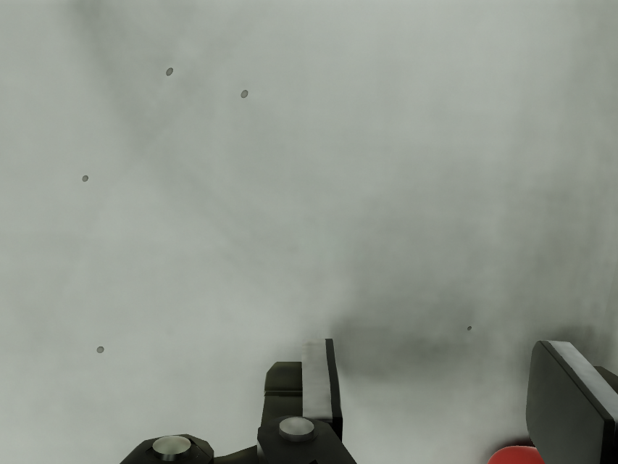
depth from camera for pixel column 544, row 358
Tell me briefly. Depth: 157 mm.
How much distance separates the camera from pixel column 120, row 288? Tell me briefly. I'd estimate 173 mm.
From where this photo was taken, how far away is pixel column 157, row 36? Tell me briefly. 149 mm.
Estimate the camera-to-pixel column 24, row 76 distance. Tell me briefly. About 152 mm.
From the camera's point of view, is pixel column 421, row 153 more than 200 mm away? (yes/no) no
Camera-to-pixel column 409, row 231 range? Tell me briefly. 168 mm, roughly.
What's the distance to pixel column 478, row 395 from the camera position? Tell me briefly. About 186 mm from the camera.
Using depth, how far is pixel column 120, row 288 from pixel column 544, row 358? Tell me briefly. Around 89 mm, point to point.
